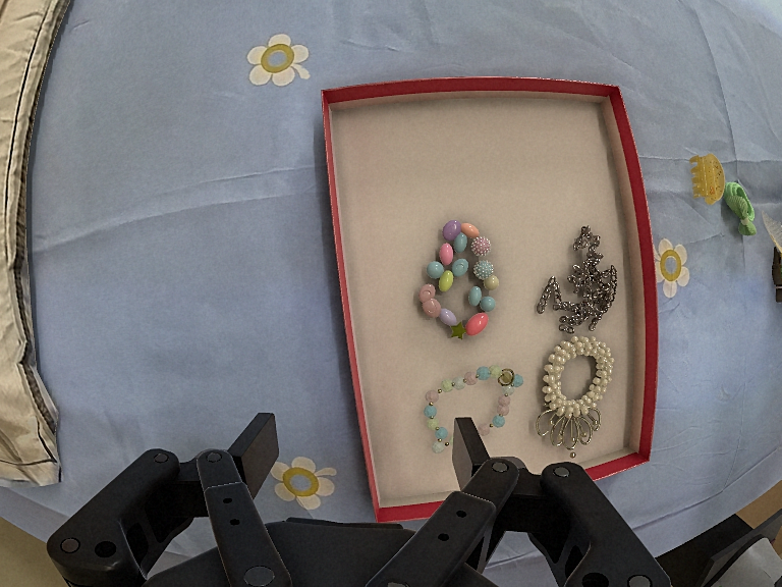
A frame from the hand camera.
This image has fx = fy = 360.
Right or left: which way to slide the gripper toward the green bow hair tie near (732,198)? right
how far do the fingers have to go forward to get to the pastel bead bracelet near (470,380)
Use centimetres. 5.9
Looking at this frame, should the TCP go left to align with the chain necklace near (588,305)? No.
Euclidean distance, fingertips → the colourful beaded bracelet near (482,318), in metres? 0.105
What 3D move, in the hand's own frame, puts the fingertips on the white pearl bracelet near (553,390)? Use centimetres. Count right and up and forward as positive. (12.0, -1.4, 7.0)
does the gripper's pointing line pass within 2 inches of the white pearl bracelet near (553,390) No.
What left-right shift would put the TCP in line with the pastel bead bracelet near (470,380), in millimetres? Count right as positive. 59
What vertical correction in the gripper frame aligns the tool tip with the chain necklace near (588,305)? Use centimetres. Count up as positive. 4.3
